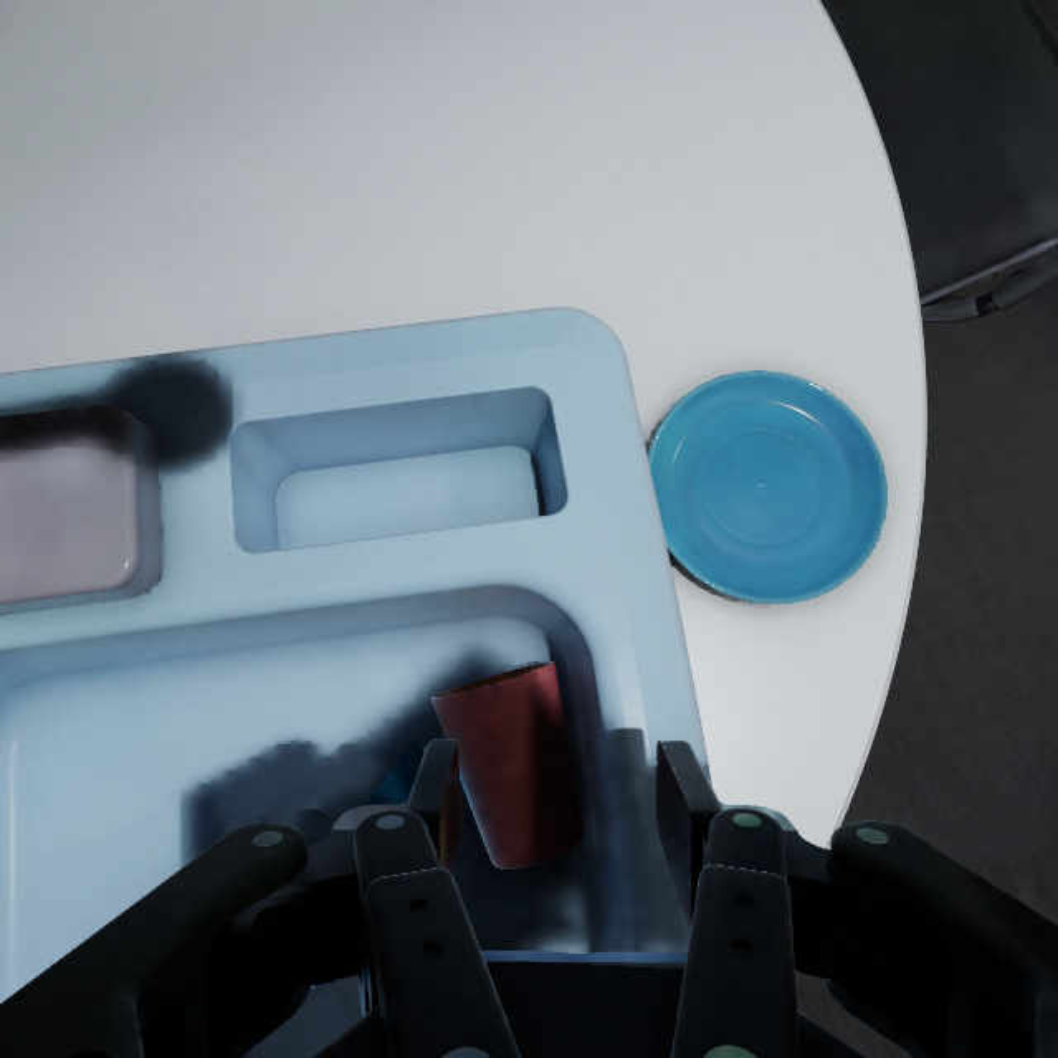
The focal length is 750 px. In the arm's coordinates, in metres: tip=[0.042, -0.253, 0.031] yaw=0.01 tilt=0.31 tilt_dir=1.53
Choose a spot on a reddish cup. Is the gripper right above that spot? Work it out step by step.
Reddish cup: pixel (534, 794)
Going straight down, the gripper lands at: (547, 757)
Error right in the picture: about -0.003 m
Error up in the picture: about -0.010 m
Picture right, in the arm's axes = (cos(yaw), sin(yaw)) = (cos(0.01), sin(0.01)) = (1.000, 0.010)
Picture up, in the arm's axes = (-sin(yaw), cos(yaw)) = (-0.010, 1.000)
Move = error right * picture right + error up * picture up = -0.003 * (1.000, 0.010) + (-0.010) * (-0.010, 1.000) = (-0.003, -0.010) m
Target = tip + move = (0.042, -0.253) + (-0.003, -0.010) = (0.039, -0.263) m
Distance to move = sqrt((-0.003)^2 + (-0.010)^2) = 0.010 m
Lined up (within 0.02 m)? 0.010 < 0.02, so yes
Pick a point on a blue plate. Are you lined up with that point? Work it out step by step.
Blue plate: pixel (782, 519)
Going straight down, the gripper lands at: (547, 757)
Error right in the picture: about 0.101 m
Error up in the picture: about 0.089 m
Picture right, in the arm's axes = (cos(yaw), sin(yaw)) = (cos(0.01), sin(0.01)) = (1.000, 0.010)
Picture up, in the arm's axes = (-sin(yaw), cos(yaw)) = (-0.010, 1.000)
Move = error right * picture right + error up * picture up = 0.101 * (1.000, 0.010) + 0.089 * (-0.010, 1.000) = (0.100, 0.090) m
Target = tip + move = (0.042, -0.253) + (0.100, 0.090) = (0.142, -0.163) m
Distance to move = sqrt(0.100^2 + 0.090^2) = 0.135 m
Lined up (within 0.02 m)? 0.135 >= 0.02, so no
